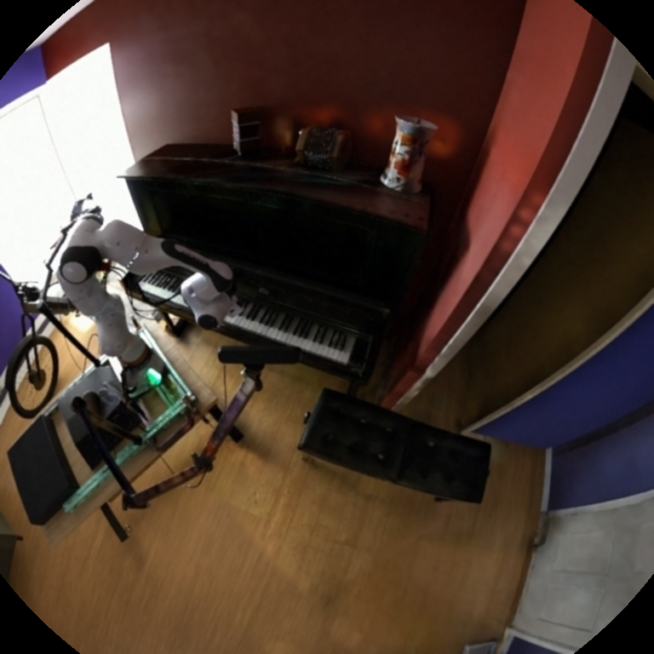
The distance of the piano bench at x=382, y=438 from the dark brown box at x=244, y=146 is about 1502 mm.
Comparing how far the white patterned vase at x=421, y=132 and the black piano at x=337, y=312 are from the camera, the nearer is the white patterned vase.
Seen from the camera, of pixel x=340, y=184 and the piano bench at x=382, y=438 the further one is the piano bench at x=382, y=438.
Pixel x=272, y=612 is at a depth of 1027 mm.
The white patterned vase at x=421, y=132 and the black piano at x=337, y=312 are 780 mm apart.
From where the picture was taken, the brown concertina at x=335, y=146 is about 924 mm away.
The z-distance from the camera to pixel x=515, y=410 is 1336 mm.
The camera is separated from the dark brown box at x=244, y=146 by 1058 mm.
